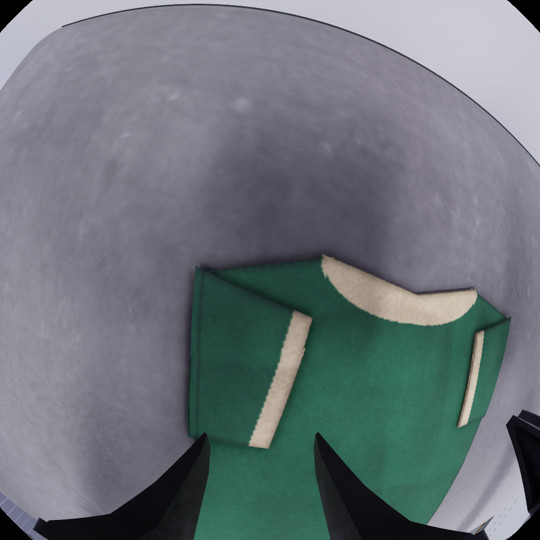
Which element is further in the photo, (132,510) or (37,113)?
(37,113)

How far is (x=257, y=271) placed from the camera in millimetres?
161

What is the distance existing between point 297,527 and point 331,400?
0.159m

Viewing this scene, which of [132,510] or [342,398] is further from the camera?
[342,398]

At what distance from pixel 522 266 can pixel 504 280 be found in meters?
0.064

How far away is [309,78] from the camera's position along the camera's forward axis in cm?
18.4

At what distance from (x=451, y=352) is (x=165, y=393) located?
0.242 metres

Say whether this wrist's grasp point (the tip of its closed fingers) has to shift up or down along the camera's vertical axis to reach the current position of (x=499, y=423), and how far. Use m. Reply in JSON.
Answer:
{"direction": "down", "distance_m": 0.134}

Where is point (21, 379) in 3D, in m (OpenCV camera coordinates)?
(-0.237, 0.104, 0.133)

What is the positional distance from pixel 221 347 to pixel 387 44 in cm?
39.5

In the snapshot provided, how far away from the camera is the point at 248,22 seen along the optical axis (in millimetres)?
185

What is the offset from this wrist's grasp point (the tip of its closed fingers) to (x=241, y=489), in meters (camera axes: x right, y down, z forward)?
(-0.020, 0.101, 0.053)

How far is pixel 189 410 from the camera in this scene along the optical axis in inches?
5.92

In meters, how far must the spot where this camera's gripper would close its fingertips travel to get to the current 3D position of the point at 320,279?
0.109

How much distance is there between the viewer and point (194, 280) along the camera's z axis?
0.528 feet

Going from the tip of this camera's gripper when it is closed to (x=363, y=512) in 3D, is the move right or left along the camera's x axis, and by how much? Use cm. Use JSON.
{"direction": "right", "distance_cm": 3.2}

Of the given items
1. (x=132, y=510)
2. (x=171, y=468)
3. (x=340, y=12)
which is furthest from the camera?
(x=340, y=12)

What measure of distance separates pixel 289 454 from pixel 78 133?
0.329 metres

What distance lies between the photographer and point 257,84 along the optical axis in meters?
0.178

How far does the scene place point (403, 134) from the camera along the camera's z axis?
19.1cm

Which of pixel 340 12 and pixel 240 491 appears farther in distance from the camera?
pixel 340 12

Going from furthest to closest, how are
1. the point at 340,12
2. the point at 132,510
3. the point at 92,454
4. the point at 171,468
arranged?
1. the point at 340,12
2. the point at 92,454
3. the point at 171,468
4. the point at 132,510

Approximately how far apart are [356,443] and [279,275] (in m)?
0.154

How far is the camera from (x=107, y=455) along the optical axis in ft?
0.458

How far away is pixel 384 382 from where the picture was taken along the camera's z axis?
0.166 m

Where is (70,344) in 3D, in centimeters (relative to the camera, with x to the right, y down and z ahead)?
(-15.7, 5.9, 14.5)

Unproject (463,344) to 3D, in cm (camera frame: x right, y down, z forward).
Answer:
(18.4, 7.1, 17.8)
